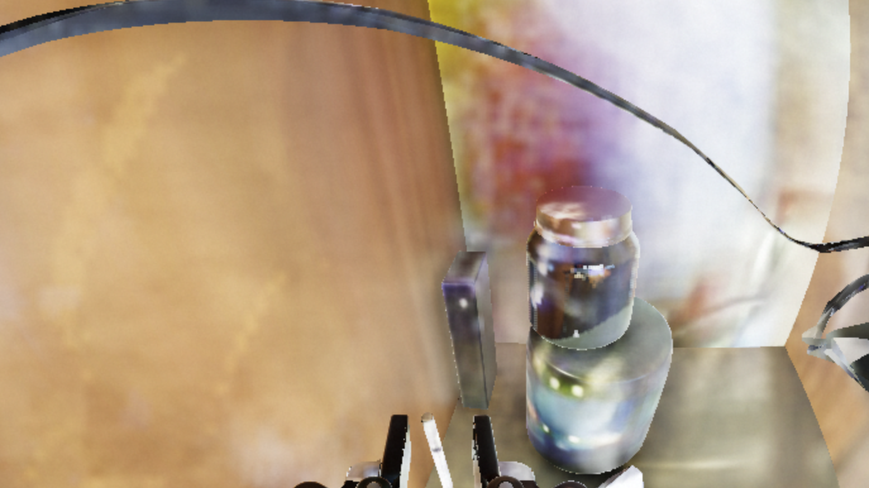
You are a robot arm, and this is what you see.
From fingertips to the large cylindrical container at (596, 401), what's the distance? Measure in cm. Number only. 9.3
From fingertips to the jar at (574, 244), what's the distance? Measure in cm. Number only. 10.6
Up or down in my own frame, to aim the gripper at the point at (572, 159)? up
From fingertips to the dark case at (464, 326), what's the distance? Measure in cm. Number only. 11.5
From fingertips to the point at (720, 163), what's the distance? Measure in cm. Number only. 26.2
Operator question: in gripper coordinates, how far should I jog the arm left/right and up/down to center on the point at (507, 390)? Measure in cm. 5.7 to the right and 8.1 down
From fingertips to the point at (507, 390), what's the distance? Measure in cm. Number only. 18.1
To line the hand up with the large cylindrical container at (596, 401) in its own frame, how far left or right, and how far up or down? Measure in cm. 8.4 to the right and 1.5 down
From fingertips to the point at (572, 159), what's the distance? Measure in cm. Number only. 20.8
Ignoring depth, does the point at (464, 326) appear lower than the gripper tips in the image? no
